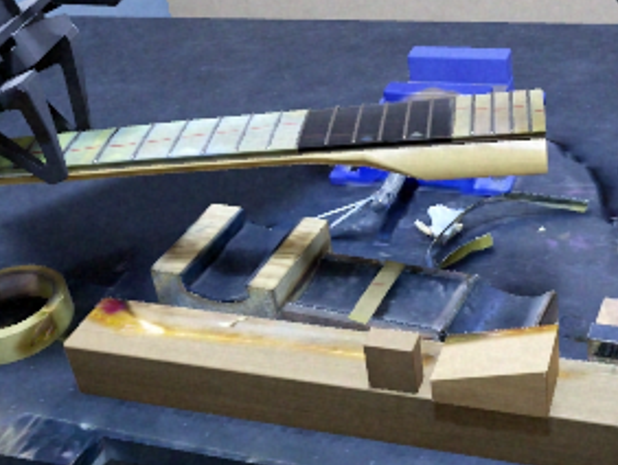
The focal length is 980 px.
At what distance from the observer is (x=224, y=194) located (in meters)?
0.880

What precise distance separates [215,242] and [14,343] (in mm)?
158

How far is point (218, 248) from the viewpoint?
0.716 meters

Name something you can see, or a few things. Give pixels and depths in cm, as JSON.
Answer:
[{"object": "yellow masking tape roll", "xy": [33, 341], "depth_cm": 72.1}, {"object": "long wooden beam", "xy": [259, 380], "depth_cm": 60.7}]

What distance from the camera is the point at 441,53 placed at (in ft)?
3.065

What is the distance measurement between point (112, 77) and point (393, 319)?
2.033 feet

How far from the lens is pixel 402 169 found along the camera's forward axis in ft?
1.956

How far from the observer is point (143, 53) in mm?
1195

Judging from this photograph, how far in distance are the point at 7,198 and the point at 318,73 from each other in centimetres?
35.4

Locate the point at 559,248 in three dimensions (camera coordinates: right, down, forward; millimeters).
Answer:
(192, 12, 735)

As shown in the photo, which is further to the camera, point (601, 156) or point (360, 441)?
point (601, 156)

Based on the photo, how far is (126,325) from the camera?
0.665m

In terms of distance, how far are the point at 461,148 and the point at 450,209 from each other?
198mm

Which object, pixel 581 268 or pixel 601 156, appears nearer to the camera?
pixel 581 268

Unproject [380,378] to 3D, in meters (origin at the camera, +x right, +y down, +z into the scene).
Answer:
(0.042, 0.084, 0.569)

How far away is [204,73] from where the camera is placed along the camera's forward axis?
1.117m

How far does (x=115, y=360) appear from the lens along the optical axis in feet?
2.123
